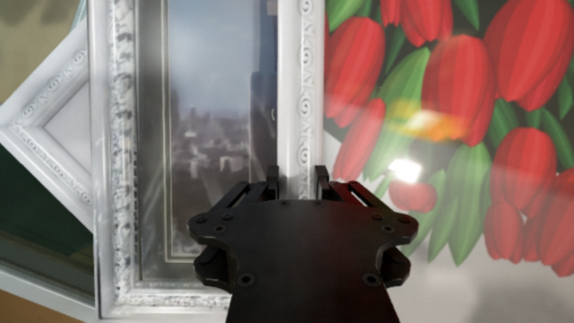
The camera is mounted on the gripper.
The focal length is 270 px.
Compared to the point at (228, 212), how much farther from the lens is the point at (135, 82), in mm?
98 mm, approximately.
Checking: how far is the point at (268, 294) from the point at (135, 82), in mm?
It comes to 203 mm.
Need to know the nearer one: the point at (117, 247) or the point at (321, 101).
The point at (321, 101) is closer to the camera.
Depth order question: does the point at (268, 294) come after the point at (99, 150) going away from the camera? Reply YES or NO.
NO
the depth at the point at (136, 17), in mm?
It's about 208 mm away.
